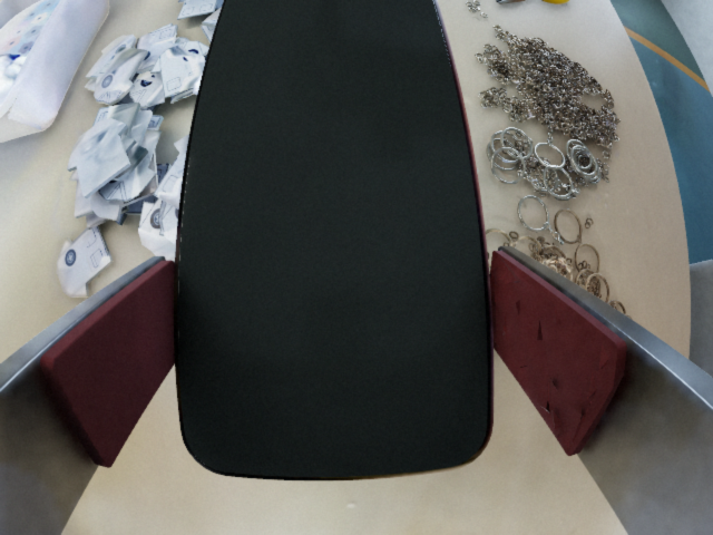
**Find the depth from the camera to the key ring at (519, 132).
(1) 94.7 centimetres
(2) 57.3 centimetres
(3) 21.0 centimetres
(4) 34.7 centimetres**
(3)

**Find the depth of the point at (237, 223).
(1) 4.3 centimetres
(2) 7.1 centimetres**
(2)

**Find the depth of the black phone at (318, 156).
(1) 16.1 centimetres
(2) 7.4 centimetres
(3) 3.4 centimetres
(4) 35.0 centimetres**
(2)

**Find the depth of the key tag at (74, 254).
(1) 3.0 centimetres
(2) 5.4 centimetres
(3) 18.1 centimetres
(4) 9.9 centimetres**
(3)

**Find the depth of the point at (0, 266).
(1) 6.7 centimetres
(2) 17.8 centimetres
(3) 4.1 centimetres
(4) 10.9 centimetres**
(2)

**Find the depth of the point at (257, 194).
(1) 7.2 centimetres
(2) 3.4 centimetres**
(1)

